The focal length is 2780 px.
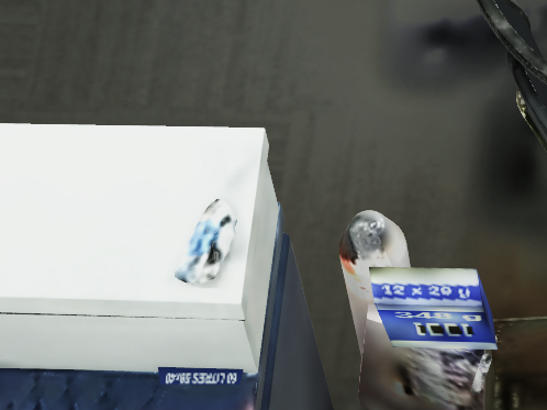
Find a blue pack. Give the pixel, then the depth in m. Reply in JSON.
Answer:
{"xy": [459, 311], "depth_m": 4.571}

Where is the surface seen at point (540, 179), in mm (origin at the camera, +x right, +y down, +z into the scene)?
(530, -50, 5501)

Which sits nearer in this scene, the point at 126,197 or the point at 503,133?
the point at 126,197

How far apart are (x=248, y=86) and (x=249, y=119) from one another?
8.0cm

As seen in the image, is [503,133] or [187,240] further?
[503,133]

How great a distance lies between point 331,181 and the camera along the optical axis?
5.561m

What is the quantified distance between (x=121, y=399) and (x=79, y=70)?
4.565 feet

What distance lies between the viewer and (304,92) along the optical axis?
5.674 m

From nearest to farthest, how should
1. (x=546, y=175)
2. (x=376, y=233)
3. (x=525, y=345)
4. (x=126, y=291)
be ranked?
(x=126, y=291)
(x=376, y=233)
(x=525, y=345)
(x=546, y=175)

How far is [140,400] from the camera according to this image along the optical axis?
177.82 inches

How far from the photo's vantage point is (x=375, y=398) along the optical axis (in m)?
5.226

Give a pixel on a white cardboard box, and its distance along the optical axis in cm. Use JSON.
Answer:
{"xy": [24, 347], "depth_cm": 452.0}

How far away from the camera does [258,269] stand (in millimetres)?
4483

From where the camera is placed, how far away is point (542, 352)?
5.186 m

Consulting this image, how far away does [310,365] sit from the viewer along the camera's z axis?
16.325 ft

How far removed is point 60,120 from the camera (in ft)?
18.758

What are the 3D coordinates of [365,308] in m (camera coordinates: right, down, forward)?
(0.164, 0.185, 4.966)

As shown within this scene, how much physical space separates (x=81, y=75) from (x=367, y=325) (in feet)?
3.652

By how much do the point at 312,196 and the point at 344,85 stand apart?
0.871 feet
